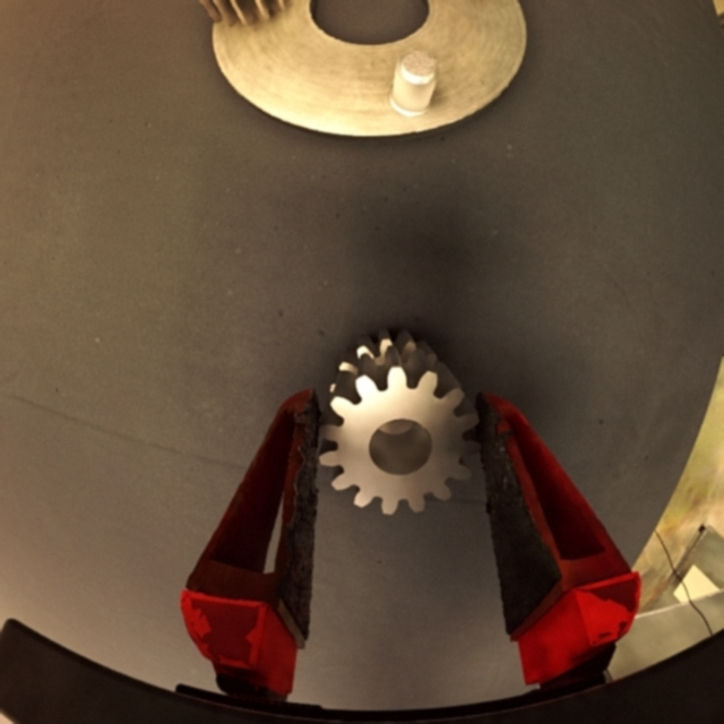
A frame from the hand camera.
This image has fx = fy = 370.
Query: Give the depth of point (629,396) relative to the camera. I need it in centimetres. Reply in plain English.
Result: Looks like 15.0 cm.
Query: Which sits further from the lens, point (672,287) or the planetary gear at (353,405)? Reply in plain English.
Result: Point (672,287), by depth.
Query: Find the depth of the silver carrier plate at (387,84). I need it in centimetres. Reply in plain English.
Result: Depth: 11.5 cm.
